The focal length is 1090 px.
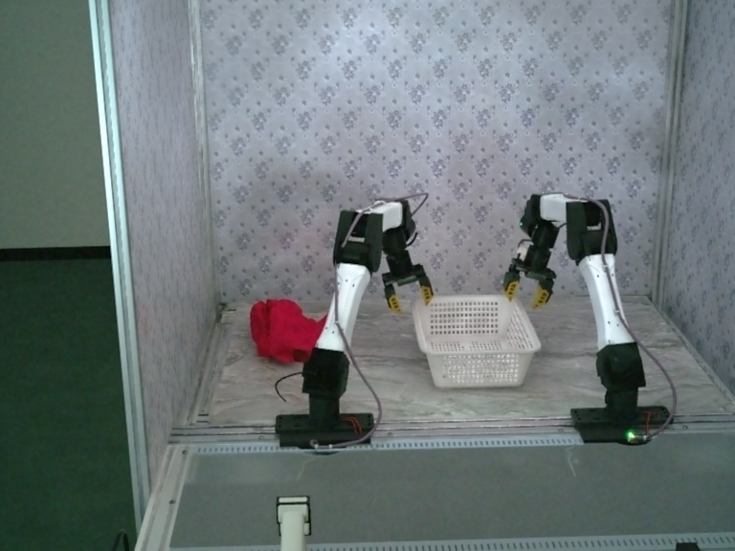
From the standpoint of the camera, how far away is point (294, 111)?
9.182 ft

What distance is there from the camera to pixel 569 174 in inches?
113.40

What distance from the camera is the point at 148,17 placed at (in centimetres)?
206.7

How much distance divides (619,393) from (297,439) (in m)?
0.65

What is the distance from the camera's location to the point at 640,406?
2316 mm

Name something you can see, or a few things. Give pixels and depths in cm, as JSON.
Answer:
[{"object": "white plastic basket", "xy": [517, 368], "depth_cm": 237.3}]

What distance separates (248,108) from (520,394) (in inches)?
40.48

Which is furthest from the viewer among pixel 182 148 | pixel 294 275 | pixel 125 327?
pixel 294 275

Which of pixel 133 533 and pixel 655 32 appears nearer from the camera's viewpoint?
pixel 655 32

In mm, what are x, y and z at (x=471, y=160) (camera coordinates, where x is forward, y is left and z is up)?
(2858, -273, 303)

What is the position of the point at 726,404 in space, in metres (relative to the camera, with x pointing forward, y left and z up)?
(2.321, -0.767, -0.275)

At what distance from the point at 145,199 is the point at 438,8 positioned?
3.553 feet

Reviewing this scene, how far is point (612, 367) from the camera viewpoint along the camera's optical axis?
7.163 feet

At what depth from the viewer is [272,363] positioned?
254.7 cm

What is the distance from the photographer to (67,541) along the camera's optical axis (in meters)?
3.24

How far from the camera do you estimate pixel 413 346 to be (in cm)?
263.2

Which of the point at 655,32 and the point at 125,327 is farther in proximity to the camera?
the point at 655,32

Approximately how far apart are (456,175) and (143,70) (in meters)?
1.10
